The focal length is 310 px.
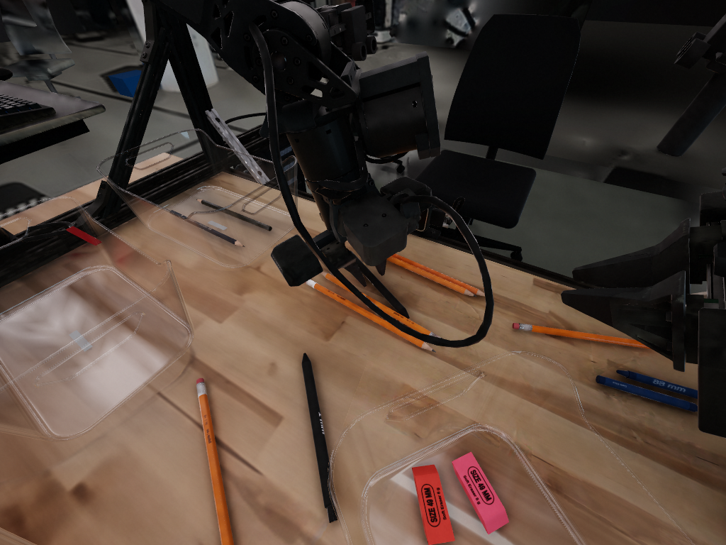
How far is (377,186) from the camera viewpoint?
7.505ft

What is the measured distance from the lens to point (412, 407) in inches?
11.63

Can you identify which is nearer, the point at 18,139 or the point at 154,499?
the point at 154,499

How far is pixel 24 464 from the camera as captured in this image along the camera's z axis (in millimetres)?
263

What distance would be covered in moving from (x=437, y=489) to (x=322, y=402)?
4.75 inches

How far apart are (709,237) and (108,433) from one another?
49.9 centimetres

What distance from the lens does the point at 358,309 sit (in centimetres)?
37.1

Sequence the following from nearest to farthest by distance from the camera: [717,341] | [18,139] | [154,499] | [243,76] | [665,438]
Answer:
[717,341]
[243,76]
[154,499]
[665,438]
[18,139]

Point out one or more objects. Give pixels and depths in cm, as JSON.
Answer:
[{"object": "orange pencil", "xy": [552, 332], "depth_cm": 34.8}, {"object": "clear bin", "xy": [60, 353], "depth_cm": 22.3}, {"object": "pink eraser", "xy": [491, 506], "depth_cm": 23.3}]

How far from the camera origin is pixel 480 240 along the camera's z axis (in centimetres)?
163.1

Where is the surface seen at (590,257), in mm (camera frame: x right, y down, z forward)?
(1265, -85, 1723)

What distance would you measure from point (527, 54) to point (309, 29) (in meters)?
1.54

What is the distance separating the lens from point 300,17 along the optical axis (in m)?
0.20

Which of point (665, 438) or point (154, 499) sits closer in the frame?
point (154, 499)

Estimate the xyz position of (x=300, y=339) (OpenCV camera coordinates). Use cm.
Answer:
(-7.0, 7.5, 35.0)

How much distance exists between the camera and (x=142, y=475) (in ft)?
0.84

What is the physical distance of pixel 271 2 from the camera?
0.642 feet

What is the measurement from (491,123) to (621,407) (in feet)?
4.84
